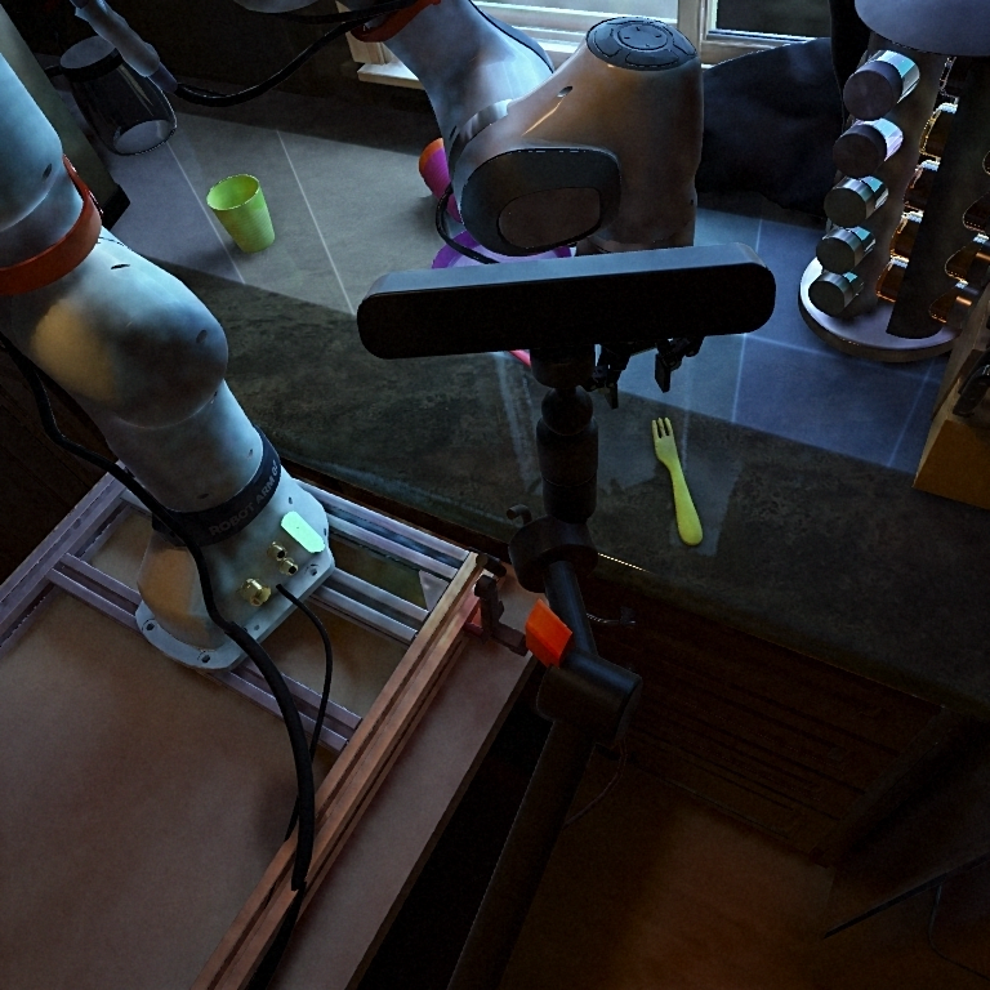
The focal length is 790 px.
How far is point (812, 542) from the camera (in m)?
0.757
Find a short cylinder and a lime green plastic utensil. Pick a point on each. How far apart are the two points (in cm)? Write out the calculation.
Short cylinder: pixel (826, 289), depth ~ 82.6 cm
Lime green plastic utensil: pixel (681, 493), depth ~ 80.5 cm
Difference across the image ~ 26.4 cm
Depth difference = 82.6 - 80.5 = 2.1 cm
Total distance = sqrt(difference across the image**2 + depth difference**2) = sqrt(26.4**2 + 2.1**2) = 26.5 cm
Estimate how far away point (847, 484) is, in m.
0.786
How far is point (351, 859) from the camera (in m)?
0.710
